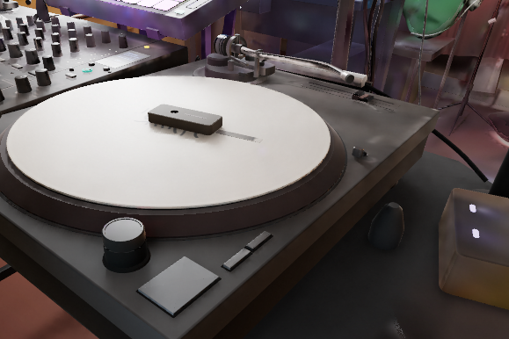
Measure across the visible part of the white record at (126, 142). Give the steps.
Physical size: about 28.4 cm
Endpoints: (6, 142), (330, 142)
Size in the image = 330 - 6 = 324 px
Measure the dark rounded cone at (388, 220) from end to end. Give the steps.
Physical size: about 4.9 cm
Endpoints: (380, 248), (395, 202)
Size in the image = sqrt((395 - 380)^2 + (248 - 202)^2) = 48 px
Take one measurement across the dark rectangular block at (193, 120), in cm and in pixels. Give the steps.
Physical size: about 7.2 cm
Endpoints: (147, 111), (221, 126)
Size in the image = sqrt((221 - 147)^2 + (126 - 111)^2) = 76 px
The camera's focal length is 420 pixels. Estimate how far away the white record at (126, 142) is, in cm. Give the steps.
Depth = focal length * physical size / size in the image = 420 * 28.4 / 324 = 36.8 cm
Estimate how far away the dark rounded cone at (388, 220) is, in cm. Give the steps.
Depth = focal length * physical size / size in the image = 420 * 4.9 / 48 = 42.9 cm
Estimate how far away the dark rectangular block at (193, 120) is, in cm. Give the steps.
Depth = focal length * physical size / size in the image = 420 * 7.2 / 76 = 39.8 cm
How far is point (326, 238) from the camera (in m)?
0.35
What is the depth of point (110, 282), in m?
0.25
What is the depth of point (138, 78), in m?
0.52
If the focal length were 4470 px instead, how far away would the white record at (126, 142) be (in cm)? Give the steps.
Depth = focal length * physical size / size in the image = 4470 * 28.4 / 324 = 391.8 cm
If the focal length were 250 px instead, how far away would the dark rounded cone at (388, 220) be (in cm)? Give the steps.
Depth = focal length * physical size / size in the image = 250 * 4.9 / 48 = 25.5 cm
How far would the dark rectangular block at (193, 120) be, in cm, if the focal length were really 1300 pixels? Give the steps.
Depth = focal length * physical size / size in the image = 1300 * 7.2 / 76 = 123.2 cm
